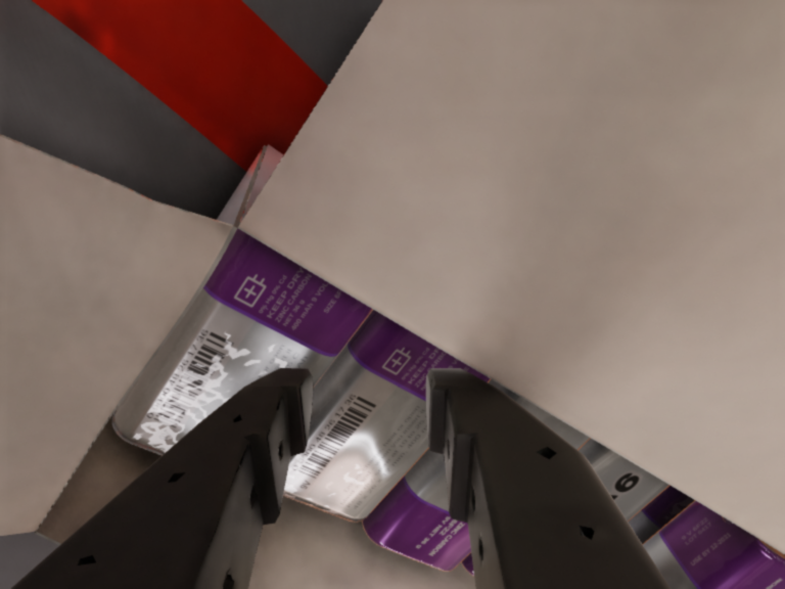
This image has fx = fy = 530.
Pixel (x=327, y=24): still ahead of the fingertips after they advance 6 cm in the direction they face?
No

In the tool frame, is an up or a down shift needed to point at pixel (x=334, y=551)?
Down

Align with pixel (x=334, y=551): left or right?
Left

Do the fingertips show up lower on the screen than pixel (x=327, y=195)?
Yes

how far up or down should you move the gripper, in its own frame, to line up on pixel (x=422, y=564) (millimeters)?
Down: 58 mm

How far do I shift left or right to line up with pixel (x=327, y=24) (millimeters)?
Left: 14 mm

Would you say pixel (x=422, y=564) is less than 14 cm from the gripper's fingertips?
Yes

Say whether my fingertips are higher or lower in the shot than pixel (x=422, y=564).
Higher

